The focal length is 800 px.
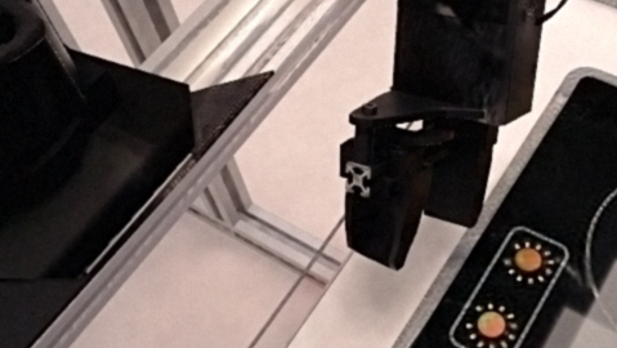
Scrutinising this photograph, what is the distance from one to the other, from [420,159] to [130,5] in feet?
1.474

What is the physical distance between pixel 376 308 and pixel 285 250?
587 mm

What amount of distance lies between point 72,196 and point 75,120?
1.26 inches

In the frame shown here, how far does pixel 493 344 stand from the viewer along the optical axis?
339 millimetres

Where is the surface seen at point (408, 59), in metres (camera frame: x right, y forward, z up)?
(0.036, 0.284, 0.041)

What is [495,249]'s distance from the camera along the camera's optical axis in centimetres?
36.3

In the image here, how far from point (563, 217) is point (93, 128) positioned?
0.218 meters

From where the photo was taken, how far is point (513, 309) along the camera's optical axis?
34.6 cm

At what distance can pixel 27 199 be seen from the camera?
350 mm

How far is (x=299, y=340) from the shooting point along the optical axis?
35.9 centimetres

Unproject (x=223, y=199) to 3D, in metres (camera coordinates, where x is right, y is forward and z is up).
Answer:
(-0.095, 0.923, -0.029)

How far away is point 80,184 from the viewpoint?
0.350 m

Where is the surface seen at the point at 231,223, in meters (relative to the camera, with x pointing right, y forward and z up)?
(-0.091, 0.966, -0.060)

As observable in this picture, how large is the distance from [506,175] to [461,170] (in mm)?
67

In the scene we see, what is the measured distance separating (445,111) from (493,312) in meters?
0.116

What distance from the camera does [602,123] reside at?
15.44 inches

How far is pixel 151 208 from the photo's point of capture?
34.2 cm

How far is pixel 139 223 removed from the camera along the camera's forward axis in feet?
1.115
